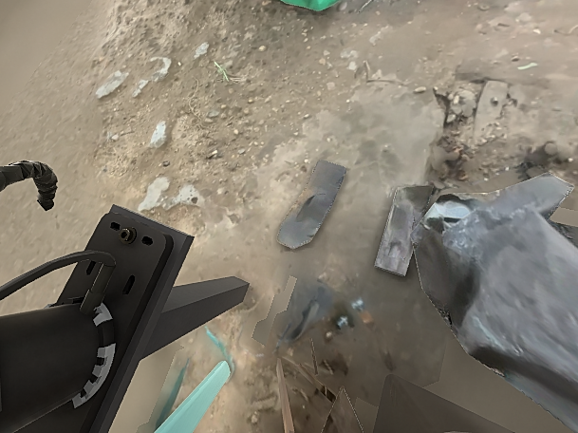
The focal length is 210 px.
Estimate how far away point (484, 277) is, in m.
0.31
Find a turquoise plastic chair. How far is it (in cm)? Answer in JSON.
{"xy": [188, 413], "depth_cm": 34.8}
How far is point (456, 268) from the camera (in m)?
0.35
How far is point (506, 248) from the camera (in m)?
0.29
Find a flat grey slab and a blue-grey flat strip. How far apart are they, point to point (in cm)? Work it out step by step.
Flat grey slab: at (396, 228), depth ≈ 46.3 cm
Blue-grey flat strip: at (326, 172), depth ≈ 53.5 cm
Difference in the image plane ≈ 18.7 cm
Depth difference = 53.5 − 46.3 = 7.2 cm
Total distance = √(difference in the image plane² + depth difference²) = √(18.7² + 7.2²) = 20.0 cm
